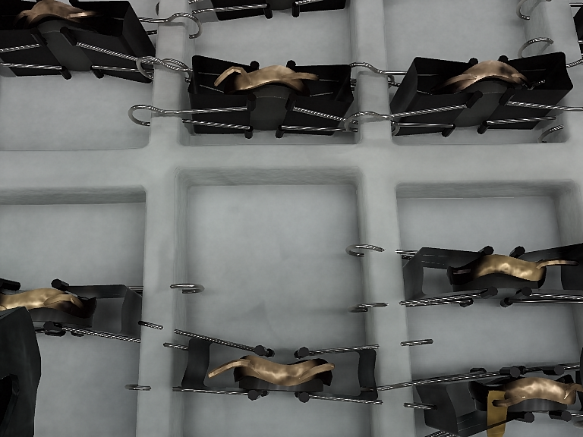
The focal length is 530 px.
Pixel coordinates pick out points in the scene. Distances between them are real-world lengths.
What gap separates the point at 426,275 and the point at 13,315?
0.215 metres

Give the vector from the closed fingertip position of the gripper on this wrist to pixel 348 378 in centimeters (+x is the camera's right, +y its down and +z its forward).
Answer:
(2.4, 5.5, 16.3)

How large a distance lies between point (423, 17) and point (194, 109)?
14.9cm

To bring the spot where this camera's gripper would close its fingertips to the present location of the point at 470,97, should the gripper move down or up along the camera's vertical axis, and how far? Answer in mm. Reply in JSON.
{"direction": "up", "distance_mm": 79}

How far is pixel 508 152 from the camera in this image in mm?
260

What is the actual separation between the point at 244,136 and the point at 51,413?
166 millimetres

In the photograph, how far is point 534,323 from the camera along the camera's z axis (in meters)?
0.263

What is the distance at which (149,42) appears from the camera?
288 mm

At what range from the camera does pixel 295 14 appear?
30.8 cm

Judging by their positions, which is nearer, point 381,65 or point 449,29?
point 381,65

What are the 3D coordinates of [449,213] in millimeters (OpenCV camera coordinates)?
(83, -3, 278)

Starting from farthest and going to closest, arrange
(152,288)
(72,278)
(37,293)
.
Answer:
(72,278) > (152,288) > (37,293)

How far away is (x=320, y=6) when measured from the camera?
308 mm

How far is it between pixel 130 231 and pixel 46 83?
100 millimetres

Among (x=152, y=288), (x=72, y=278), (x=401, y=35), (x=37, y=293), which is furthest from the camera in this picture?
(x=401, y=35)

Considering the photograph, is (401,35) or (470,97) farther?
(401,35)

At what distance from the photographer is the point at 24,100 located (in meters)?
0.294

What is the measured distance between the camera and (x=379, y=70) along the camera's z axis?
0.268 meters

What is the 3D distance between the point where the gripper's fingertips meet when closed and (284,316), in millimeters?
173

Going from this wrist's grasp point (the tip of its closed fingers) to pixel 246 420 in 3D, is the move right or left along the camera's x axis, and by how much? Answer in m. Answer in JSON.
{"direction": "left", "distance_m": 0.024}

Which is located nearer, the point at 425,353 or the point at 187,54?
the point at 425,353

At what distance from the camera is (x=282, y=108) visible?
26.4 cm

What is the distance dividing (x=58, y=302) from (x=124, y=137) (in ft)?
0.339

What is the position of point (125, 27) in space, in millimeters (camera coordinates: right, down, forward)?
(-81, -93, 261)

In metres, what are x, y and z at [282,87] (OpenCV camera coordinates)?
(-0.005, -0.063, 0.256)

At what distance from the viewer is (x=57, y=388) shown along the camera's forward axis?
0.831 feet

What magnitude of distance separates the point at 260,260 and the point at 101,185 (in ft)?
0.281
